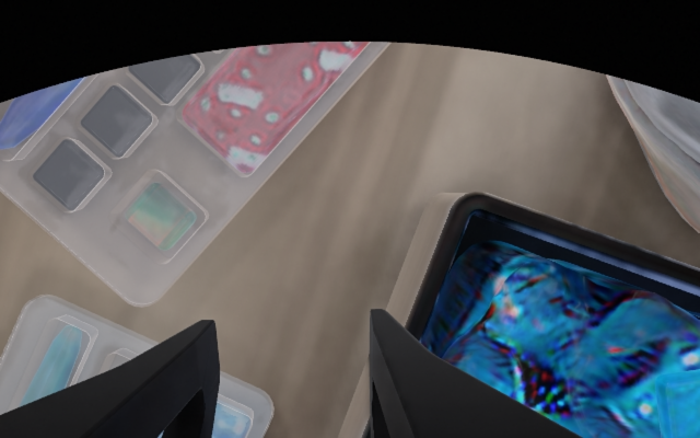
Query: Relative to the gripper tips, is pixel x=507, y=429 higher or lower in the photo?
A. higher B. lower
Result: B. lower
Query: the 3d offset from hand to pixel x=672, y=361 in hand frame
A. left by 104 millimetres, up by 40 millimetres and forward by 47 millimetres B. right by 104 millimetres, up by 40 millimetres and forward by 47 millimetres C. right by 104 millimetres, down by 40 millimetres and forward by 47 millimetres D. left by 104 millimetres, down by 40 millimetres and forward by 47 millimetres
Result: C. right by 104 millimetres, down by 40 millimetres and forward by 47 millimetres
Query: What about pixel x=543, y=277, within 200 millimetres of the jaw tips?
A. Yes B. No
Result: A. Yes
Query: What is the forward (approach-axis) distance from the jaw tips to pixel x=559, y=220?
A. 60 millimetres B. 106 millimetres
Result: A. 60 millimetres
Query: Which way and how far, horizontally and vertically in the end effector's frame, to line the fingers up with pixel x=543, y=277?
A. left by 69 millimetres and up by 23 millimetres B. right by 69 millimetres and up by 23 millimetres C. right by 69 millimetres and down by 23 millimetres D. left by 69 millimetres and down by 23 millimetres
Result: C. right by 69 millimetres and down by 23 millimetres
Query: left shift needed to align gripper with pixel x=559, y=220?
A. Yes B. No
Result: B. No
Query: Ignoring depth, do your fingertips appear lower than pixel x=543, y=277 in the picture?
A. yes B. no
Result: A. yes
